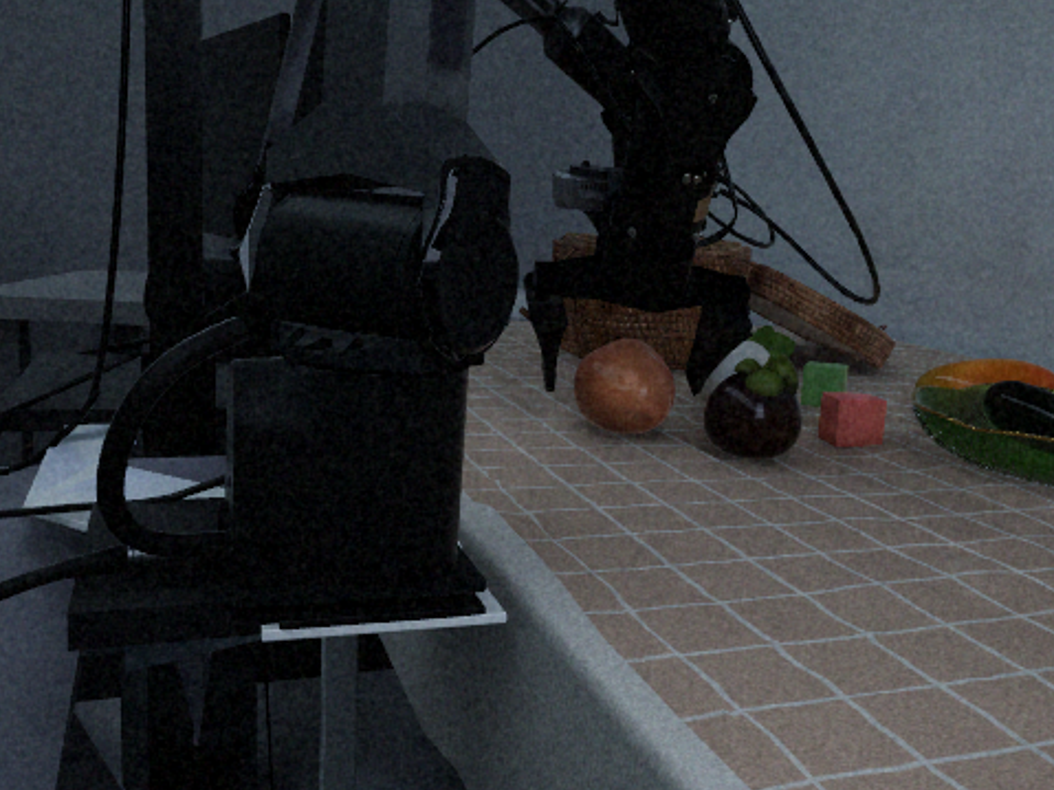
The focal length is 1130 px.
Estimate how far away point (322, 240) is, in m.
0.424
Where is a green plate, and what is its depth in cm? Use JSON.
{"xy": [971, 439], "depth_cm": 69.3}
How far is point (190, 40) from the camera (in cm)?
65.8
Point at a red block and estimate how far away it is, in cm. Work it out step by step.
Position in the image: (857, 430)
Opposite edges: (818, 419), (884, 419)
Span in the image = 884 - 818 = 66 px
Real span ~ 4.7 cm
Distance = focal length * real span / span in the image = 1130 * 4.7 / 66 = 80.5 cm
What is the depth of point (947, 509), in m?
0.636
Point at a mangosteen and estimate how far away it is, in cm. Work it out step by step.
Position in the image: (769, 408)
Opposite edges: (753, 358), (753, 459)
Span in the image = 459 - 358 = 101 px
Real span ~ 6.4 cm
Distance = focal length * real span / span in the image = 1130 * 6.4 / 101 = 71.6 cm
